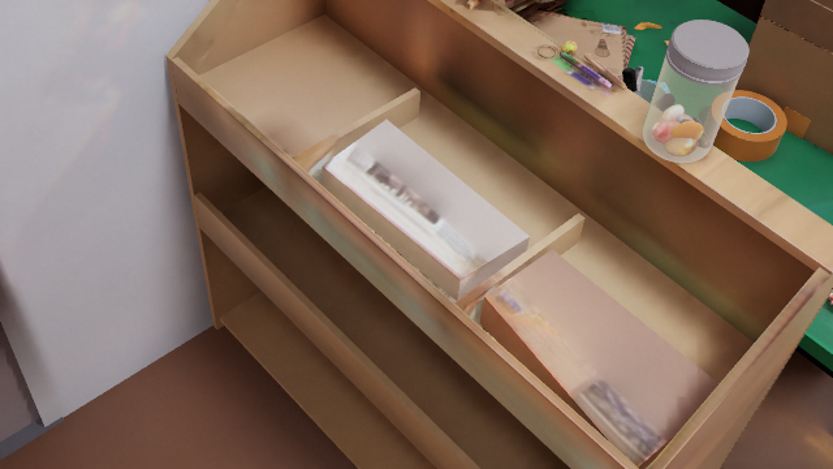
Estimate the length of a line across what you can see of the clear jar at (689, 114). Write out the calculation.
Real span: about 8.3 cm
Endpoints: (650, 102), (720, 125)
Span in pixels = sqrt((720 - 650)^2 + (125 - 102)^2) = 74 px
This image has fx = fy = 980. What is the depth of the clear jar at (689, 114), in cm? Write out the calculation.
Depth = focal length * real span / span in pixels = 980 * 8.3 / 74 = 109.9 cm
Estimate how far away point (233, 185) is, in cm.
179.6
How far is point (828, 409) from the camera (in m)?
2.018
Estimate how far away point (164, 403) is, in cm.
192.7
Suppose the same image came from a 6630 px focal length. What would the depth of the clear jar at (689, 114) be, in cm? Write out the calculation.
Depth = focal length * real span / span in pixels = 6630 * 8.3 / 74 = 743.6 cm
